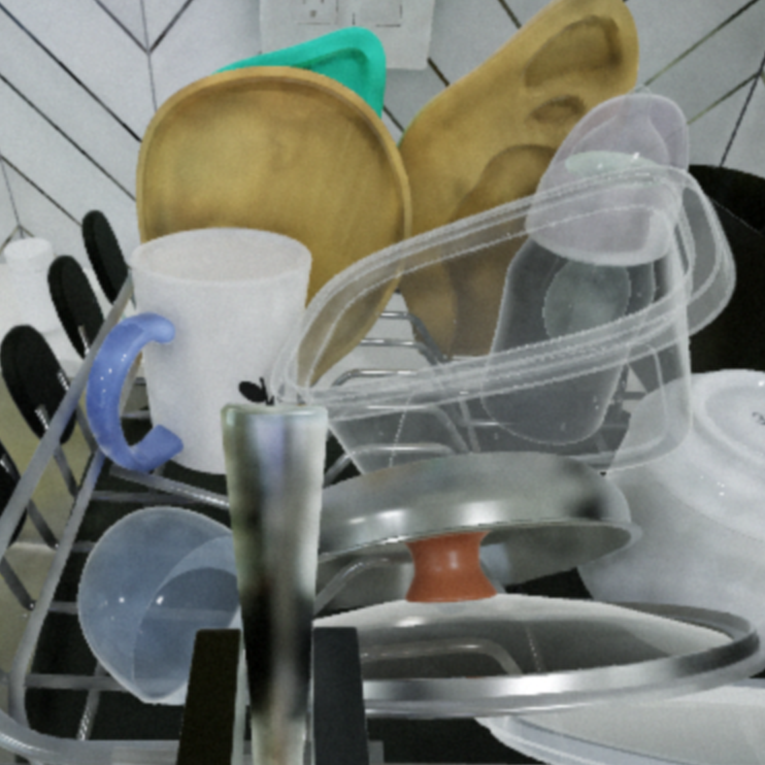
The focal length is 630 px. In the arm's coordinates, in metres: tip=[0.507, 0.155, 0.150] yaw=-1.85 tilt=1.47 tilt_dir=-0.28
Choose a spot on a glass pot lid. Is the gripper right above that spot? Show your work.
Glass pot lid: pixel (570, 658)
Where the gripper would land: below the image
Offset right in the image ≈ 0.062 m
Offset up in the image ≈ 0.019 m
Image right, in the arm's axes = (cos(yaw), sin(yaw)) = (cos(-1.85), sin(-1.85)) = (-0.276, -0.961)
Image up, in the arm's axes = (-sin(yaw), cos(yaw)) = (0.961, -0.276)
Move = offset right * image right + offset up * image up = 0.062 * (-0.276, -0.961) + 0.019 * (0.961, -0.276) = (0.001, -0.065) m
New position = tip + move = (0.507, 0.155) + (0.001, -0.065) = (0.508, 0.090) m
Distance to move = sqrt(0.001^2 + (-0.065)^2) = 0.065 m
Lined up (within 0.02 m)? 0.065 >= 0.02, so no
